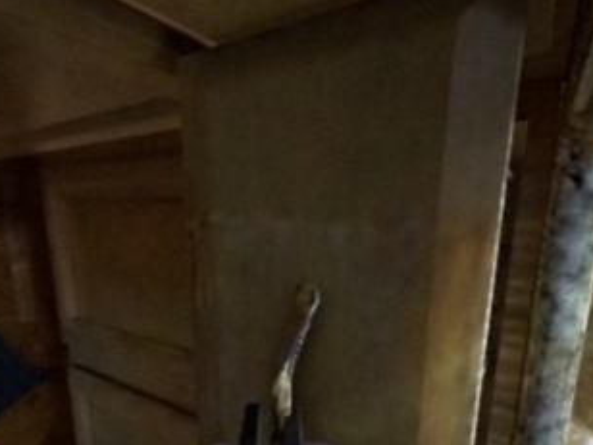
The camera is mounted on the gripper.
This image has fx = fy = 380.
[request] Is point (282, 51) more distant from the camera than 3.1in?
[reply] yes
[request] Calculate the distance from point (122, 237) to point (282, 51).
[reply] Point (122, 237) and point (282, 51) are 19.3in apart.
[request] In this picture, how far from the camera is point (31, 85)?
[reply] Relative to the camera, point (31, 85) sits at a depth of 11.2in.
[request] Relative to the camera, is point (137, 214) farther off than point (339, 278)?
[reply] yes
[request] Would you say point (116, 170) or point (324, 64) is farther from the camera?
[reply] Between point (116, 170) and point (324, 64), the one lying at greater depth is point (116, 170).
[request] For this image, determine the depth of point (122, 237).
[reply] From the look of it, point (122, 237) is 22.6in from the camera.
